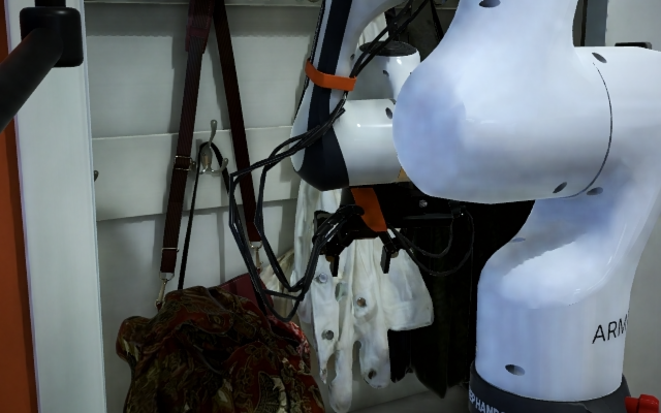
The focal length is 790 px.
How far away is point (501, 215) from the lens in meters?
1.531

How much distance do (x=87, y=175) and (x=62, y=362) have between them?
0.568 ft

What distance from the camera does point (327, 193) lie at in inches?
54.08

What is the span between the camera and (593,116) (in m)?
0.522

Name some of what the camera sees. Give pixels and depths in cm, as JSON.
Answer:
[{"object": "sling bag", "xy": [201, 12], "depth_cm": 130.3}]

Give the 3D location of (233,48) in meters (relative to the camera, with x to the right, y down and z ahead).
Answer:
(-0.171, -0.281, 1.399)

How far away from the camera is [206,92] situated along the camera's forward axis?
1388 millimetres

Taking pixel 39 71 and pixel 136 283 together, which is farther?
pixel 136 283

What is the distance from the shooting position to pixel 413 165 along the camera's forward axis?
531 millimetres

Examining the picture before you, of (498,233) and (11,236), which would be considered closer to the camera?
(11,236)

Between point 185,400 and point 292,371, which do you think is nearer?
point 185,400

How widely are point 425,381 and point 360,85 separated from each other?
0.846 m

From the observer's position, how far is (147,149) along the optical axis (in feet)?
4.385

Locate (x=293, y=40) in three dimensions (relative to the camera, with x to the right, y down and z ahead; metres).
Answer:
(-0.068, -0.305, 1.454)

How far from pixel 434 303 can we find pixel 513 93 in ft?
3.559

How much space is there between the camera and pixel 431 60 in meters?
0.530

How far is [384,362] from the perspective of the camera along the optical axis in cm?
146.5

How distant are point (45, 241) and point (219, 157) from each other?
723 millimetres
